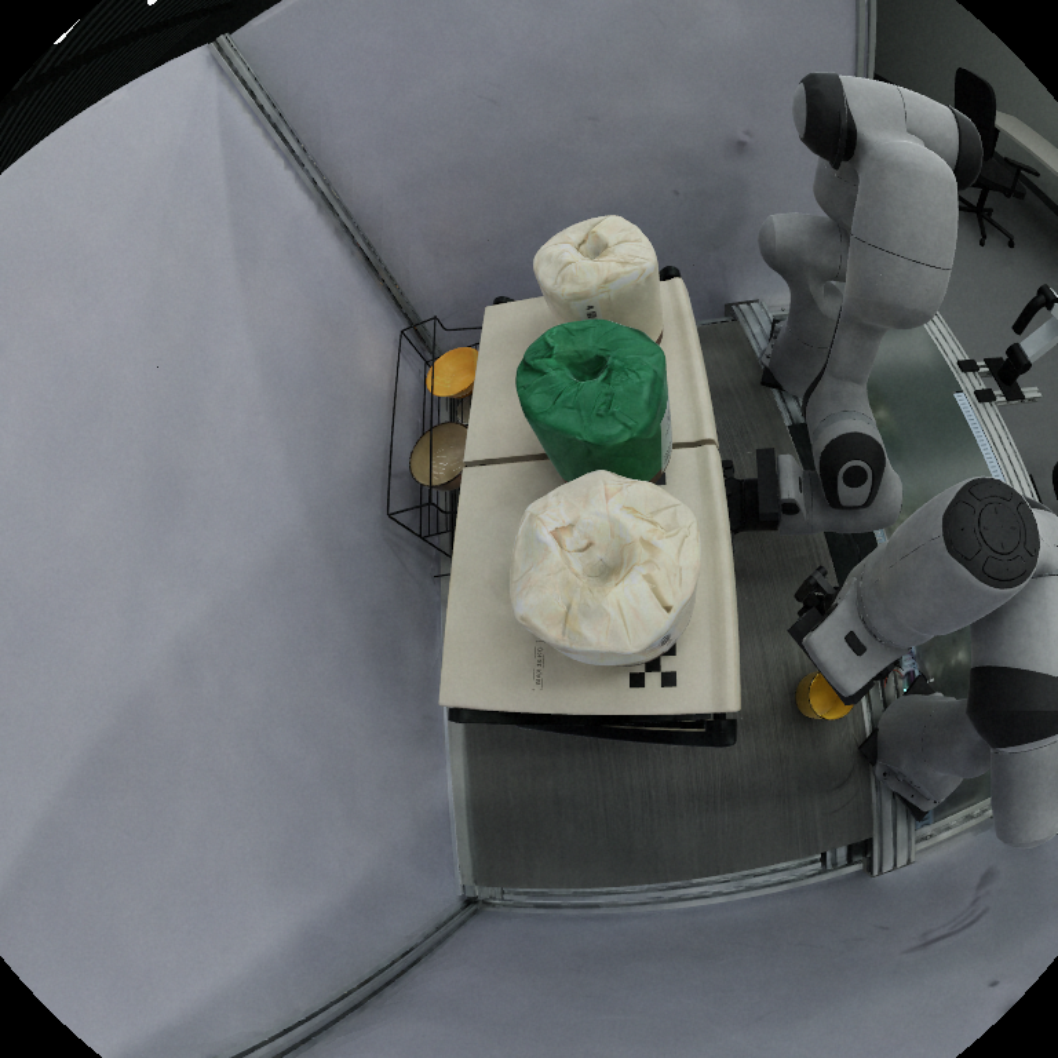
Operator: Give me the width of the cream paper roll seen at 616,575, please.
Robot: 114 millimetres
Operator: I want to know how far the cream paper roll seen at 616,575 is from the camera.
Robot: 274 millimetres
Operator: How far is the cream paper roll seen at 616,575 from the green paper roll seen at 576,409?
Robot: 118 millimetres
